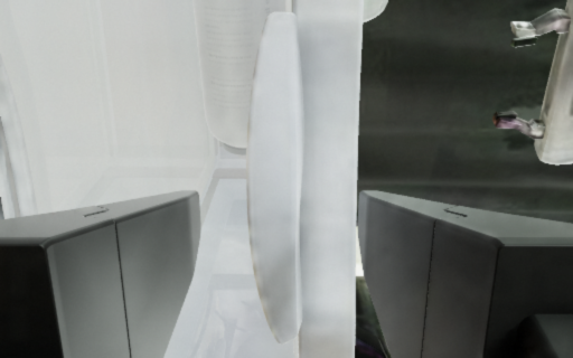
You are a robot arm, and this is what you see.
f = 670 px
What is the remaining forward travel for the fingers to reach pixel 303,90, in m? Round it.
~0.02 m

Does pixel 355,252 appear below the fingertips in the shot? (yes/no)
Yes

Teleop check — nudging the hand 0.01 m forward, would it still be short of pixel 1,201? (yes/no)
Yes

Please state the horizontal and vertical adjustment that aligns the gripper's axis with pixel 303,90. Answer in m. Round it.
Right by 0.01 m and up by 0.02 m

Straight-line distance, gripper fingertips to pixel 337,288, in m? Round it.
~0.04 m

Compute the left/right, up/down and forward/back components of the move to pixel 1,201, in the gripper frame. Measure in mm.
Left by 74 mm, down by 11 mm and forward by 26 mm

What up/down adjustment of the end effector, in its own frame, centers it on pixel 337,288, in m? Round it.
Down by 0.03 m

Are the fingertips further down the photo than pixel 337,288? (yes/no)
No

